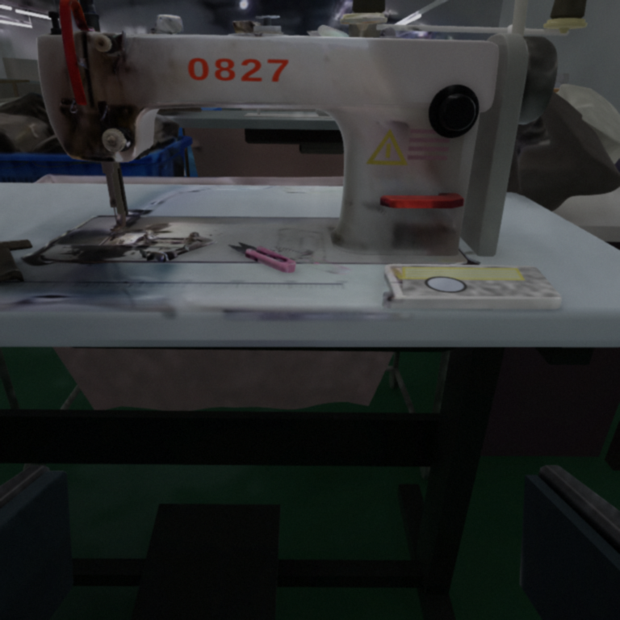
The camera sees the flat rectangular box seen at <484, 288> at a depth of 17.3 inches.
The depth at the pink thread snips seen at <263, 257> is 20.1 inches.
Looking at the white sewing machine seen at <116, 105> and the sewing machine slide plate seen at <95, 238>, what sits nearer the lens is the white sewing machine.
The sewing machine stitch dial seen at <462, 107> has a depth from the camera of 18.2 inches.
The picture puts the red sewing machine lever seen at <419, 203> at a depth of 19.2 inches.
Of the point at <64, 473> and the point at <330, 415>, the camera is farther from the point at <330, 415>.
